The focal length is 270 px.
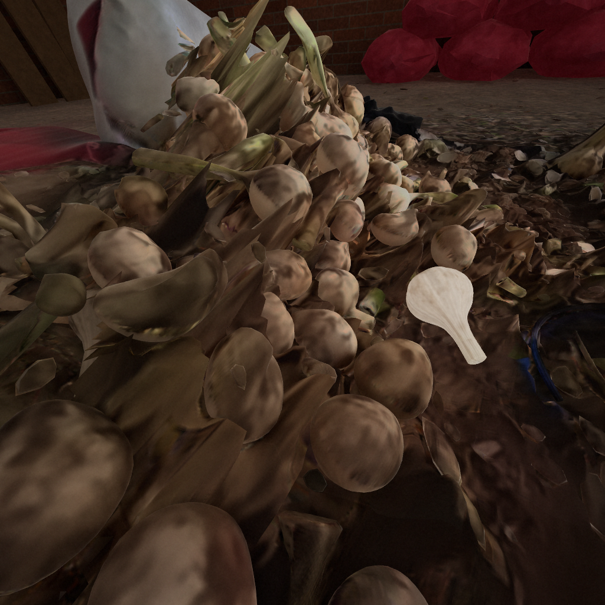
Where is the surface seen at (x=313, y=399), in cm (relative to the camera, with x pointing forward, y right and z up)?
(12.4, 0.5, -4.5)

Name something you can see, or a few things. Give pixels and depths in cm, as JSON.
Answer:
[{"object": "white garlic bulb", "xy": [449, 303], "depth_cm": 18.5}]

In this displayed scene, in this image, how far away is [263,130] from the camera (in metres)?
0.269

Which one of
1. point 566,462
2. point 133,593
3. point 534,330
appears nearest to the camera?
point 133,593

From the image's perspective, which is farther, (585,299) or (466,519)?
(585,299)

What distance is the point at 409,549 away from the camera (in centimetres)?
12.5

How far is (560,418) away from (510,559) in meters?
0.090

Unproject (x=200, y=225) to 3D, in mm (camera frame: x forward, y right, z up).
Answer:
(199, -76, 57)

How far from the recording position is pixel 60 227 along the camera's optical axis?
0.170 m

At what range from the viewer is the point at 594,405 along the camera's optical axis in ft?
0.547

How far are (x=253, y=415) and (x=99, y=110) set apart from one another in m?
0.753

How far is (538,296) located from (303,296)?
20.7 cm

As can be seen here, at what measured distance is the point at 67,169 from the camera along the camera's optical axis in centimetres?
59.3

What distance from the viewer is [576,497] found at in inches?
5.73

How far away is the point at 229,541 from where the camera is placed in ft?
0.307

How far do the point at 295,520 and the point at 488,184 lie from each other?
19.28 inches

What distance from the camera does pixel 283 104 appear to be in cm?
25.0

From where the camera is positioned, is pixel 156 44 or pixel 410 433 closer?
pixel 410 433
